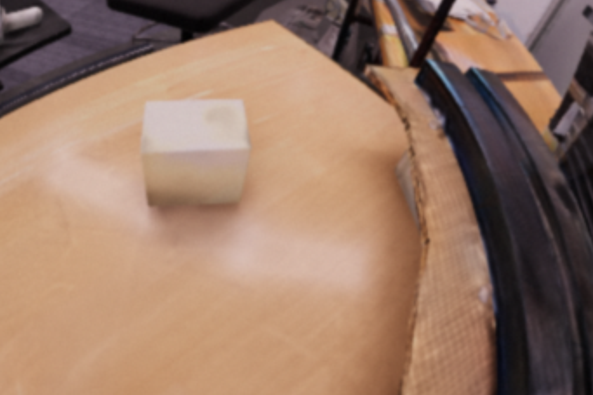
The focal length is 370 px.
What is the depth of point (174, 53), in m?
0.276
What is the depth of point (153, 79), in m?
0.250
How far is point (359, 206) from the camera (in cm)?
22.9
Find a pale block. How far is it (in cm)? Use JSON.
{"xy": [211, 145], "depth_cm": 16.6}
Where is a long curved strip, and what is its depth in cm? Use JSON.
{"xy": [524, 361], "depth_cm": 10.9}
